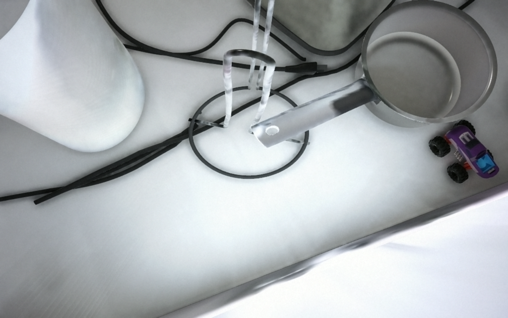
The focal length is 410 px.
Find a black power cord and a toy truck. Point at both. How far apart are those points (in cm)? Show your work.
Black power cord: at (212, 62), depth ≈ 53.7 cm
Toy truck: at (471, 151), depth ≈ 49.1 cm
Gap across the image ≈ 33.7 cm
Depth gap = 53.7 - 49.1 = 4.6 cm
Straight-line distance = √(gap across the image² + depth gap²) = √(33.7² + 4.6²) = 34.0 cm
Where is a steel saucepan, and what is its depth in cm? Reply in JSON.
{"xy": [439, 45], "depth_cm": 54.1}
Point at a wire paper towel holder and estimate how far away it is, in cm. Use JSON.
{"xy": [225, 65], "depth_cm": 27.7}
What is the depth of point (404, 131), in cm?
54.0
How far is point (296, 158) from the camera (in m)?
0.522
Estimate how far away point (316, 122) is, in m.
0.432
